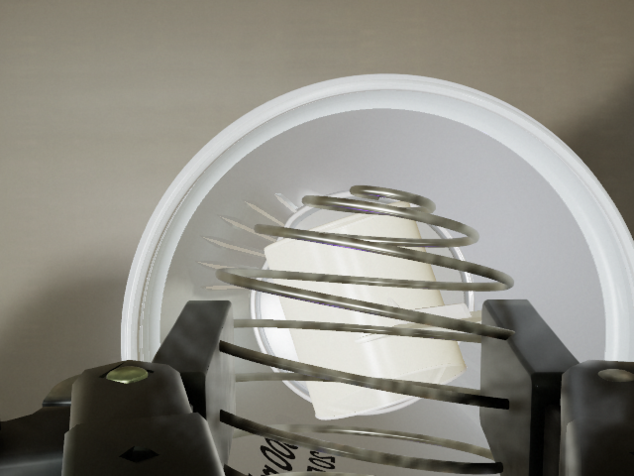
Tell me: the silver spring at pixel (236,277) or the surface at (414,435), which is nearer the camera? Answer in a sentence. Of the silver spring at pixel (236,277) and the surface at (414,435), the one in front from the camera's view is the silver spring at pixel (236,277).
Tell me: the surface at (141,57) or the surface at (149,398), which is nearer the camera? Answer in a sentence. Of the surface at (141,57) and the surface at (149,398), the one in front from the camera's view is the surface at (149,398).
What's the length of the vector from the surface at (338,66) to the silver spring at pixel (236,277)? Round it. Answer in a sentence. The vector from the surface at (338,66) to the silver spring at pixel (236,277) has a length of 7 inches.
